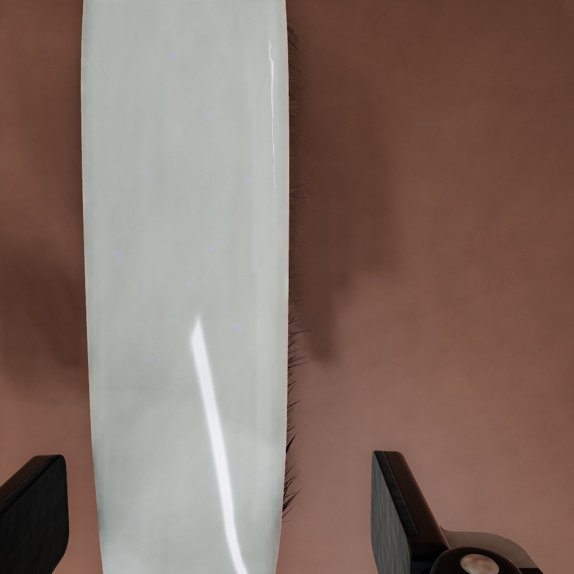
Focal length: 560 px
Along the gripper's pointing direction, how far is the fingertip plane from the surface at (x=18, y=119)?
[A] 13 millimetres
[B] 36 millimetres
[C] 22 millimetres
B
Which side of the fingers is the surface at (x=18, y=119) on, and how far over?
[A] left 59 millimetres
[B] right 59 millimetres
A
To point the jaws dead-on at the surface at (x=505, y=485), how much should they move horizontally and vertically in the end effector's frame?
[A] left 80 millimetres, down 20 millimetres
[B] right 80 millimetres, up 20 millimetres
[C] left 80 millimetres, up 20 millimetres
[D] right 80 millimetres, down 20 millimetres
D
What's the distance from the claw tips to the surface at (x=63, y=351)?
[A] 115 millimetres
[B] 37 millimetres
[C] 65 millimetres
C
Moving forward 96 millimetres along where it's aimed, does the hand stay short of the surface at (x=505, y=485)?
[A] Yes
[B] No
B
